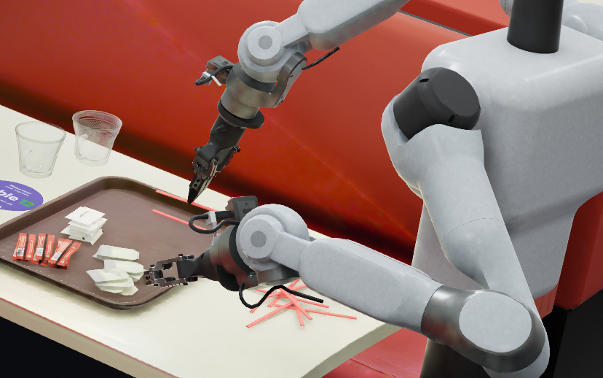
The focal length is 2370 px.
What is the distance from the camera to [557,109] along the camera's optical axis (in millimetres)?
3200

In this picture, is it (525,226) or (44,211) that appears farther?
(44,211)

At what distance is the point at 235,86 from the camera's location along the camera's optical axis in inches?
145.91

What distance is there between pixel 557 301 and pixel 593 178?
1.398 metres

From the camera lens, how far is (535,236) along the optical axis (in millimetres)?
3342

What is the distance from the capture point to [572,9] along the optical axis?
11.415 feet

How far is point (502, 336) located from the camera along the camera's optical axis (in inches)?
115.74

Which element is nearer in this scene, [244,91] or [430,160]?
[430,160]

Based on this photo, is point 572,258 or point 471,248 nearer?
point 471,248

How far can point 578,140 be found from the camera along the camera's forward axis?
10.762 feet

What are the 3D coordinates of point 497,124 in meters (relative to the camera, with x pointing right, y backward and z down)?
(0.263, -3.176, -0.086)

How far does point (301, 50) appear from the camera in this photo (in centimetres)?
373.0

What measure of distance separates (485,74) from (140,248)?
81.0 cm

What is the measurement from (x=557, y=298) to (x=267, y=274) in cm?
171.1

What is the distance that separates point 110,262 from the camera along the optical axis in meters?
3.667

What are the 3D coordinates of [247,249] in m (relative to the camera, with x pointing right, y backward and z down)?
(-0.070, -3.108, 0.079)

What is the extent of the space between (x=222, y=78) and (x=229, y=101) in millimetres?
42

